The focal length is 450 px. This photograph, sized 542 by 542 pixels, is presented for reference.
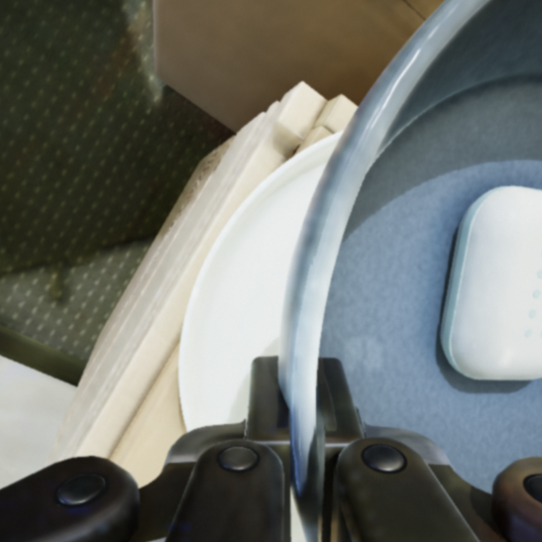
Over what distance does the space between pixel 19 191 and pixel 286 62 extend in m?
0.653

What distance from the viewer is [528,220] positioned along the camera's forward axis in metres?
0.125

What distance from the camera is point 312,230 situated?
0.074 m

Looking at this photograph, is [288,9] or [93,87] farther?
[93,87]

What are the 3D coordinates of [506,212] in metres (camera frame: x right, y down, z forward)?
(0.067, -0.017, 0.126)

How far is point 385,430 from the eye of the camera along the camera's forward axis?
0.073 meters

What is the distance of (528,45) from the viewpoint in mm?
111

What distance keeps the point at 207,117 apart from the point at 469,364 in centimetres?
88.4

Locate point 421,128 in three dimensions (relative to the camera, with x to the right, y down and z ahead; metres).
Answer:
(0.042, -0.040, 0.125)

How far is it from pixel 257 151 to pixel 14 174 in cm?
76.6

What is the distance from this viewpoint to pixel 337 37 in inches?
13.67

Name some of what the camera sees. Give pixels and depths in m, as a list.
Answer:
- white rounded box [498, 317]: 0.128 m

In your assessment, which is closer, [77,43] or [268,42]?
[268,42]

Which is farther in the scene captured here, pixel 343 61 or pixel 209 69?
pixel 209 69

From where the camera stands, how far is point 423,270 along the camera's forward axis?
0.138 meters

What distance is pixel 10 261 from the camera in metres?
0.878

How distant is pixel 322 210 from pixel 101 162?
910 mm

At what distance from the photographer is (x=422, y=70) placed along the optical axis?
0.242ft
